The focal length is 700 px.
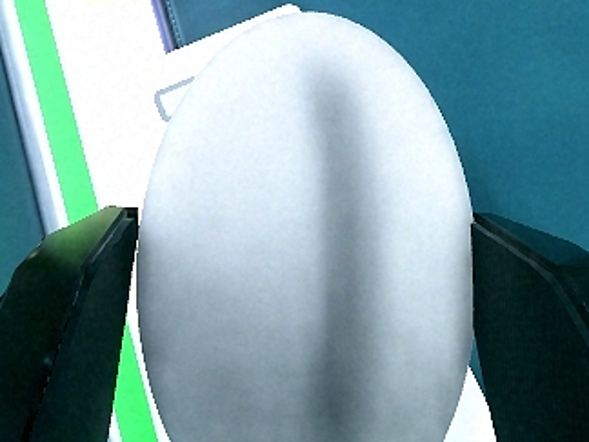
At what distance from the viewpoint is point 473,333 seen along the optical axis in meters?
0.104

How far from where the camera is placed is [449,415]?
10.1cm

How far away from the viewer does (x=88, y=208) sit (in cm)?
18.1

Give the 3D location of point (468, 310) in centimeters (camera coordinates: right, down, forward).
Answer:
(2.4, 1.2, 10.3)

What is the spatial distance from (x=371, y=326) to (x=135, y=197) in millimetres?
97

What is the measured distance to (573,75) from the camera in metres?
0.187

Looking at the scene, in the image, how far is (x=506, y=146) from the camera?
7.25 inches

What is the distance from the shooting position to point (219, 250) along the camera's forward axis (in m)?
0.097

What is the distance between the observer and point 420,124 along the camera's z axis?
0.341 feet

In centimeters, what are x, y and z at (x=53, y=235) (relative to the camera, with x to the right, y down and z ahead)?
(-3.1, 0.2, 8.7)

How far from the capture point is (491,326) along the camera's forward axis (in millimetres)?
96

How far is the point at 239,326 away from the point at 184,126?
0.096ft

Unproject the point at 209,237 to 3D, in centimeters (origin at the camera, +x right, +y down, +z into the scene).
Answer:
(-1.2, 0.2, 9.8)

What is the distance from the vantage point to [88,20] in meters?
0.184
